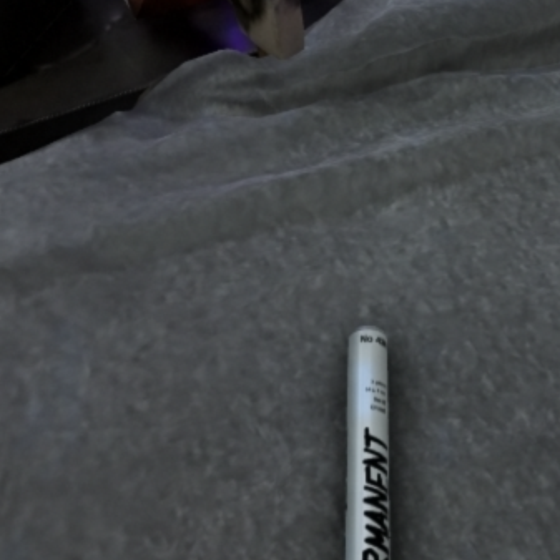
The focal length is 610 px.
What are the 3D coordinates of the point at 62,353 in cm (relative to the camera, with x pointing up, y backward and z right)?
(-2.9, -24.0, -7.7)

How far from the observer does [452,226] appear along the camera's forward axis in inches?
9.82

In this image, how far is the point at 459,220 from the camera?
0.823ft

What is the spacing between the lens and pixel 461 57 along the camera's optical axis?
0.969 ft

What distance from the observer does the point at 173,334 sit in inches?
9.24

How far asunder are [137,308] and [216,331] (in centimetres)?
3.3

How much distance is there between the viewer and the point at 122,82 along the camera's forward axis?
32.8cm

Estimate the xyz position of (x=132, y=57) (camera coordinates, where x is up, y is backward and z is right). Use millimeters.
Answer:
(100, -339, -65)

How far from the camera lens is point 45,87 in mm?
333

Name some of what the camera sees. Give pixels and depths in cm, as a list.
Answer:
- permanent marker (359, 534): 16.6 cm

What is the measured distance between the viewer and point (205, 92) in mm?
312

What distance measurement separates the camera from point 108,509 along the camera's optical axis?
0.199 m

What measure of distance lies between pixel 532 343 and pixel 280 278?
99 mm

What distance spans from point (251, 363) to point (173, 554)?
0.230 feet

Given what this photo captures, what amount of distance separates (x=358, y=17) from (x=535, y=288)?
0.516 ft
